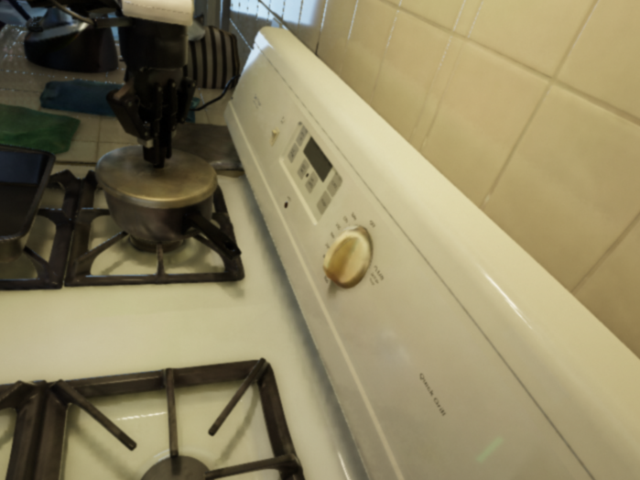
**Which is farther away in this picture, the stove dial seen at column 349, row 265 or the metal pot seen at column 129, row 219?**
metal pot

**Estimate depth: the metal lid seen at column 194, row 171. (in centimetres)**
59.7

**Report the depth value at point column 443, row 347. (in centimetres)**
25.1

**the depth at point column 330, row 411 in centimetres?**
43.5

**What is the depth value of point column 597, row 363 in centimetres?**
19.4

